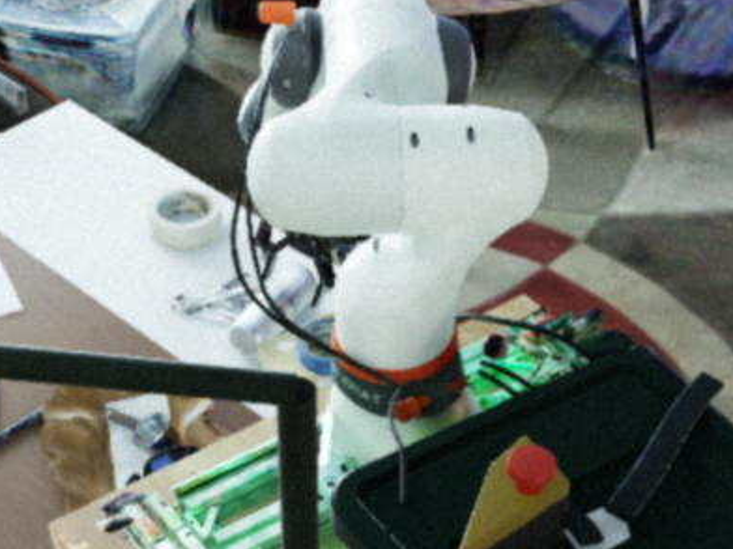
Question: So how far away from us is the black curved strip at pixel (662, 437) in this picture? A rough figure will do.
Answer: 1.4 meters

Question: Which lies at a shorter distance from the camera: point (120, 337) or point (732, 157)?
Answer: point (120, 337)

Question: Is point (417, 42) more remote from the camera than the white tape roll at pixel (161, 230)?
Answer: no

Question: Compute the depth of point (301, 322) in camera coordinates. A rough figure will do.
Answer: 2.3 meters

Question: Give me the range from the camera to point (653, 8). A rough figure will do.
Answer: 3.8 meters

Question: Along the viewing direction, how far away is point (199, 478)? A rough figure will do.
Answer: 1.6 meters

Question: Give me the range from the camera to point (328, 260). A rough figure will do.
Answer: 2.3 meters

